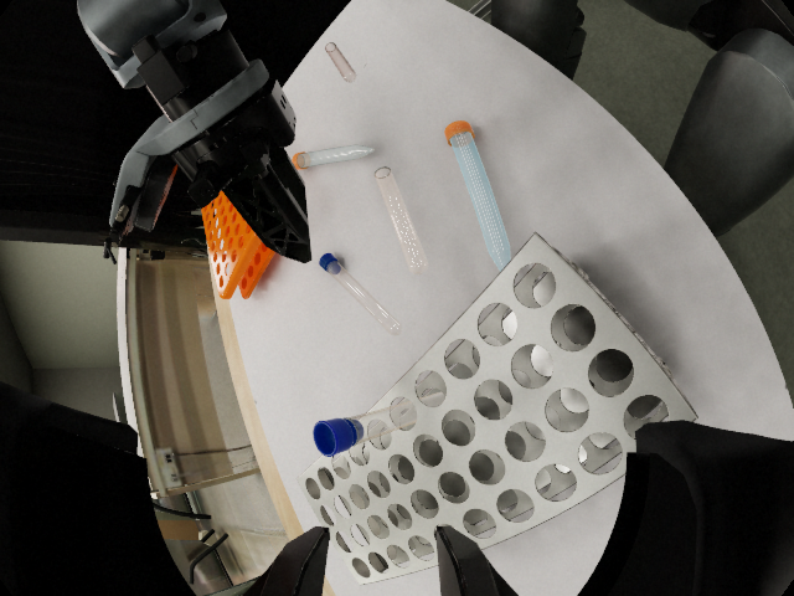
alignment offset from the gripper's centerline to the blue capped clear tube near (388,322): 3mm to the left; 49mm up
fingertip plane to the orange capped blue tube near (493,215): 119mm
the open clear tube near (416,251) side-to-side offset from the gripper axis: 18mm to the right
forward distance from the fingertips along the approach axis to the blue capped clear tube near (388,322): 171mm
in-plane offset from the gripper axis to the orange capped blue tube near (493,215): 65mm to the right; 123mm up
